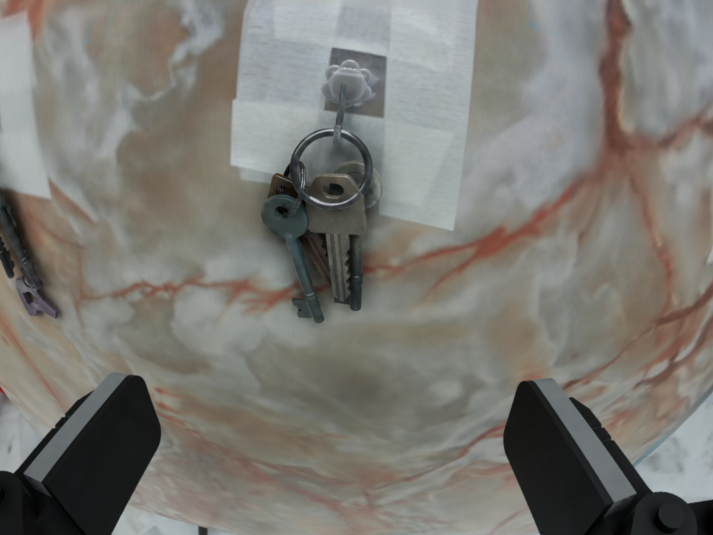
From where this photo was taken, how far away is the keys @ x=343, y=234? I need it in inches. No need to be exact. Roughly 6 inches.
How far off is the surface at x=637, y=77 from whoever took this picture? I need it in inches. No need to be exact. The camera is 5 inches from the surface at x=637, y=77.
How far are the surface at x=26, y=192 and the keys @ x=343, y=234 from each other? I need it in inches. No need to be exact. About 8 inches.
